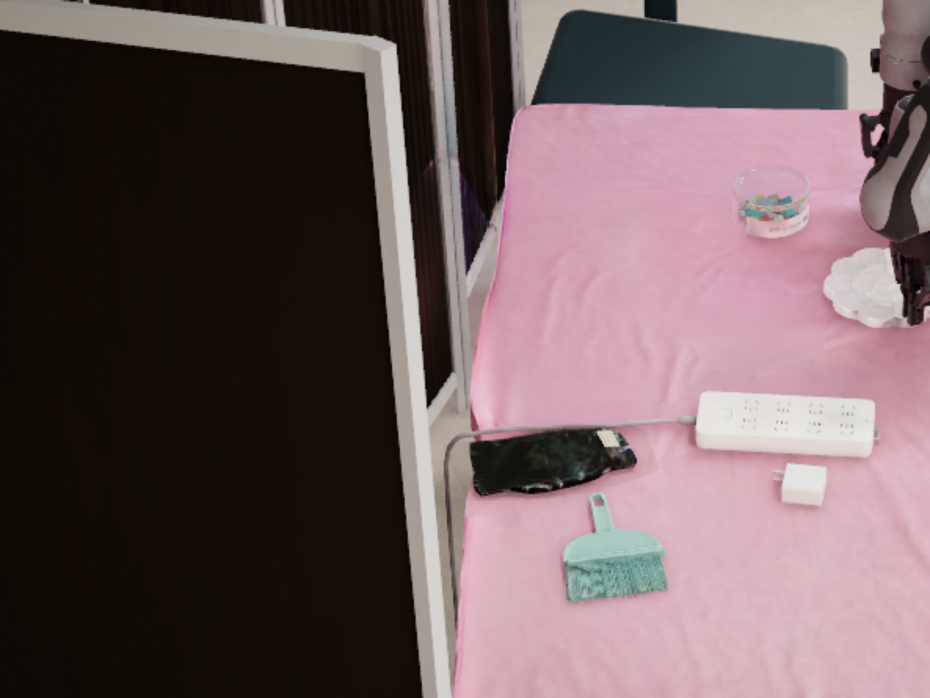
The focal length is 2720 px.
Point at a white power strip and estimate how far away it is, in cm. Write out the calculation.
Location: (830, 421)
Opposite edges: (690, 419), (879, 429)
Span in pixels = sqrt((879 - 690)**2 + (429 - 419)**2) = 189 px
Physical span ~ 24.6 cm
Depth = focal length * physical span / span in pixels = 2720 * 24.6 / 189 = 354.0 cm
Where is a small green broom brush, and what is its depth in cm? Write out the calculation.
Location: (615, 552)
Opposite edges: (563, 550), (656, 539)
Span in pixels = sqrt((656 - 563)**2 + (550 - 539)**2) = 94 px
Physical span ~ 11.7 cm
Depth = focal length * physical span / span in pixels = 2720 * 11.7 / 94 = 338.6 cm
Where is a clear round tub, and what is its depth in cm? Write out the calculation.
Location: (777, 226)
Opposite edges: (734, 219), (808, 217)
Span in pixels = sqrt((808 - 734)**2 + (219 - 217)**2) = 74 px
Physical span ~ 10.8 cm
Depth = focal length * physical span / span in pixels = 2720 * 10.8 / 74 = 397.0 cm
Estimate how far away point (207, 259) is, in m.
2.532
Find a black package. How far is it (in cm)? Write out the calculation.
Location: (475, 465)
Opposite edges: (453, 475), (652, 449)
Span in pixels = sqrt((652 - 453)**2 + (475 - 449)**2) = 201 px
Physical span ~ 25.9 cm
Depth = focal length * physical span / span in pixels = 2720 * 25.9 / 201 = 350.5 cm
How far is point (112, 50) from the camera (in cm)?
241.4
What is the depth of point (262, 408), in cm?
263.2
